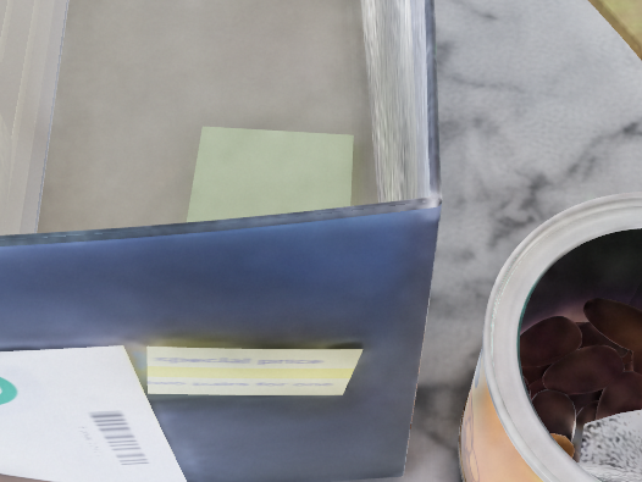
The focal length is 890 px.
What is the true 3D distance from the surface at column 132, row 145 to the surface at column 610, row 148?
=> 16.0 centimetres.
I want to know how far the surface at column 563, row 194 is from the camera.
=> 28.8 centimetres.
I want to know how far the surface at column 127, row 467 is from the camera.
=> 21.3 centimetres.
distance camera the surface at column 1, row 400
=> 17.9 centimetres.
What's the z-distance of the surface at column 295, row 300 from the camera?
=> 15.6 centimetres.
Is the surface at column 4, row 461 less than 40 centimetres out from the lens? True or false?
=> True.
